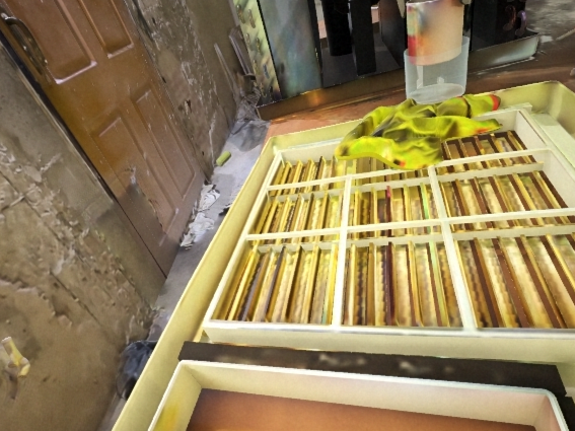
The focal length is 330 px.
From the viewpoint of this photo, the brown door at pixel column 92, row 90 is 50.9 in away.
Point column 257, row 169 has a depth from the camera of 18.3 in.
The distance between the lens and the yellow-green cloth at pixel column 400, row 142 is 15.0 in.
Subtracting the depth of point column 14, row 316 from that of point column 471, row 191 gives -18.6 in.
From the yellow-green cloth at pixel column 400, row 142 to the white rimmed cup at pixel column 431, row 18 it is 9.2 in.
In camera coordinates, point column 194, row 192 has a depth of 80.0 in.
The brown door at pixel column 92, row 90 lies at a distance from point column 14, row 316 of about 35.0 in.
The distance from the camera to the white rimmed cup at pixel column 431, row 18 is 19.2 in.
